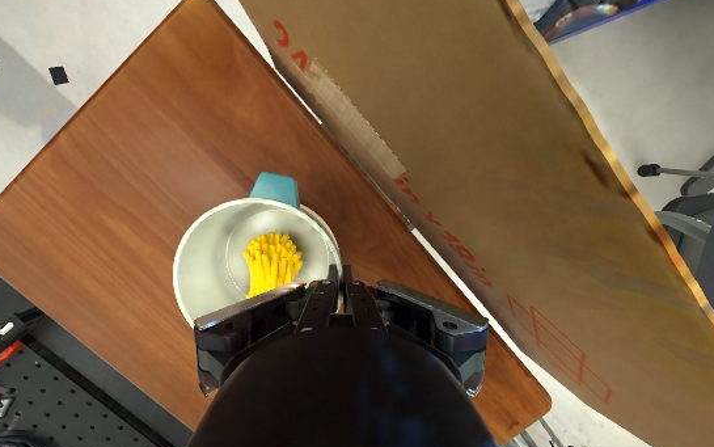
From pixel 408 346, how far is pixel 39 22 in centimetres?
153.2

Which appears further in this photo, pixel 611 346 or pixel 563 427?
pixel 563 427

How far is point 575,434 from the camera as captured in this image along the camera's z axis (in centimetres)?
133.9

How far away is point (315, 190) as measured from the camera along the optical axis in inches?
9.50

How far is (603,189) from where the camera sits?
10.5 centimetres

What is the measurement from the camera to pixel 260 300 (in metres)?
0.117

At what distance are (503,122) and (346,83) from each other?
0.415 feet

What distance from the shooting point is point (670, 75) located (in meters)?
1.079

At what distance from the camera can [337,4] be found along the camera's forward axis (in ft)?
0.474

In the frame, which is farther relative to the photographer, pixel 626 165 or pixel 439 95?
pixel 626 165

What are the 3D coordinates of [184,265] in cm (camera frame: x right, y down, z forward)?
(-13.1, 3.1, 17.1)

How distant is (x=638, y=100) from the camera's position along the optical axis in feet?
3.546

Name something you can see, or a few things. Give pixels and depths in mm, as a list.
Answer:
- brown cardboard panel (570, 261): 158 mm

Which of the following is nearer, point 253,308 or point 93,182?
point 253,308

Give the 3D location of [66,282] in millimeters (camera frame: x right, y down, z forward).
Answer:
(-302, 61, 225)

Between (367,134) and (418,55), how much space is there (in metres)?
0.100

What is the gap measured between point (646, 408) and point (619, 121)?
1319mm

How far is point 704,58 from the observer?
1085 mm
